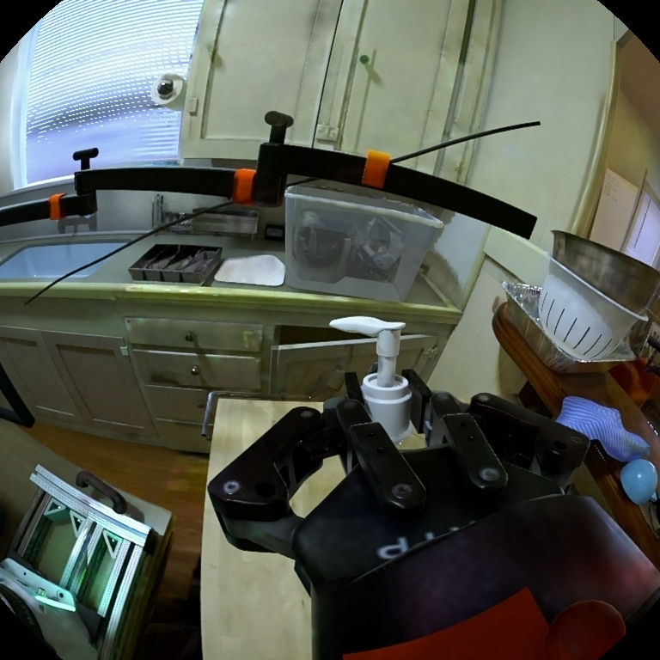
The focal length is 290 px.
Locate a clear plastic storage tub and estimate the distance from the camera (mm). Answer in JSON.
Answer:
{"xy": [358, 243], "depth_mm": 776}

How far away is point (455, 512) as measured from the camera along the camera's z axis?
0.061 metres

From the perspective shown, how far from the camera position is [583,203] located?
1.415 feet

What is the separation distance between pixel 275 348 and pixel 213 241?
0.623m

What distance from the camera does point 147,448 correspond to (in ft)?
3.796

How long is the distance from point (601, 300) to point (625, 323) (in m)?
0.078

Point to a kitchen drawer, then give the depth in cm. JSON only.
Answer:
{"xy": [197, 336], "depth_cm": 84.9}

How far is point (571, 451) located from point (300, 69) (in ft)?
3.115

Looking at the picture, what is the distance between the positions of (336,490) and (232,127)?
90.9 centimetres

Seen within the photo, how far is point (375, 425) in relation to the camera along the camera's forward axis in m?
0.096

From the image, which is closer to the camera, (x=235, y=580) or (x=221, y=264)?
(x=235, y=580)

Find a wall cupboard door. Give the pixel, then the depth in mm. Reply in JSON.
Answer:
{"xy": [465, 108], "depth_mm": 683}

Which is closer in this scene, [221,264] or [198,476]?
[221,264]

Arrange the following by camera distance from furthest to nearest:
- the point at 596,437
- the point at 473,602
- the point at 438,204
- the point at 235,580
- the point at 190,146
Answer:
the point at 190,146 > the point at 596,437 > the point at 235,580 > the point at 438,204 > the point at 473,602

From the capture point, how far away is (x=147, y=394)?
0.975m

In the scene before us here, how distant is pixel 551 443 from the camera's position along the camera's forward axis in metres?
0.077

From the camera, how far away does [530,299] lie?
55.6 centimetres

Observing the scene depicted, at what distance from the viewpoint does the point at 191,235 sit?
1134 millimetres

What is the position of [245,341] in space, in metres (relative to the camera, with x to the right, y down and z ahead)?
(-0.264, 0.036, 0.887)

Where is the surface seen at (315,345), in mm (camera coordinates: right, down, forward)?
(-40, 45, 818)

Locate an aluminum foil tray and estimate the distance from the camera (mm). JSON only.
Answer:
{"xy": [518, 297], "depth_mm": 545}
